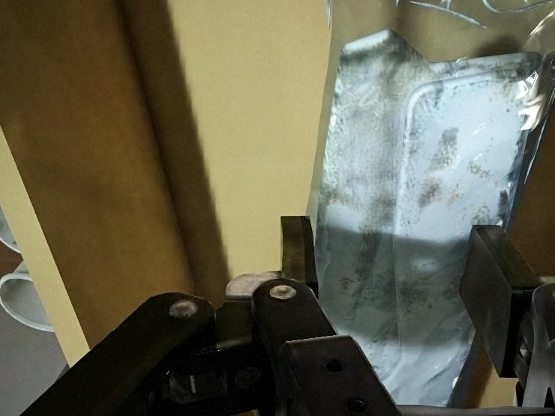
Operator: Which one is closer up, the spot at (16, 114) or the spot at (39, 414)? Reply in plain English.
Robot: Of the spot at (16, 114) and the spot at (39, 414), the lower depth value goes to the spot at (39, 414).
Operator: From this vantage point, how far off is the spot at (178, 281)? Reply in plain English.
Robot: The spot at (178, 281) appears at a camera distance of 28.1 cm.
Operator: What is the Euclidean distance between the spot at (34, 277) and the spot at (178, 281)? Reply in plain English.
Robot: distance from the spot at (34, 277) to the spot at (178, 281) is roughly 8.3 cm
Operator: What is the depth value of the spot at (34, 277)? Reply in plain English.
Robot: Looking through the camera, the spot at (34, 277) is about 20.6 cm away.
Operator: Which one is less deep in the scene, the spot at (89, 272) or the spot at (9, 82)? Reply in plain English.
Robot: For the spot at (89, 272) versus the spot at (9, 82), closer to the camera is the spot at (9, 82).
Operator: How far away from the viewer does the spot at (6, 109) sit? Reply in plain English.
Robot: Measured from the camera, the spot at (6, 109) is 17.8 cm away.
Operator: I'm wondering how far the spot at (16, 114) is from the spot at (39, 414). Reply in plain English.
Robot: The direct distance between the spot at (39, 414) and the spot at (16, 114) works out to 11.2 cm.
